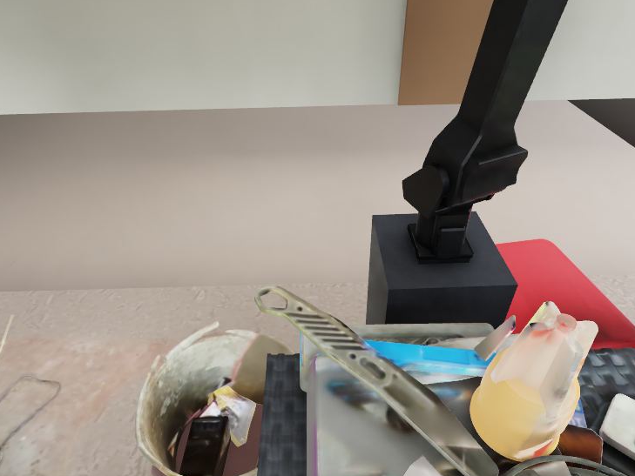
- Depth to the long slotted grey strip @ (348, 345), please.
- Around 26.2 centimetres.
- Is the bottle @ (503, 419) more remote from the camera than pixel (286, 313)?
- No.
- I'd like to know the distance between the bottle @ (503, 419) and the long slotted grey strip @ (348, 345).
- Around 9.5 centimetres.
- Where along the depth axis is pixel (121, 450), counting from the camera?
- Around 99.4 centimetres.
- Can you see whether pixel (562, 436) or pixel (200, 459) is farther from the camera?
- Pixel (200, 459).
- Of the two, pixel (89, 429) and pixel (169, 428), which one is farther back?
- Pixel (89, 429).
- What's the depth of pixel (100, 251) in this frame?
- Around 158.9 centimetres.
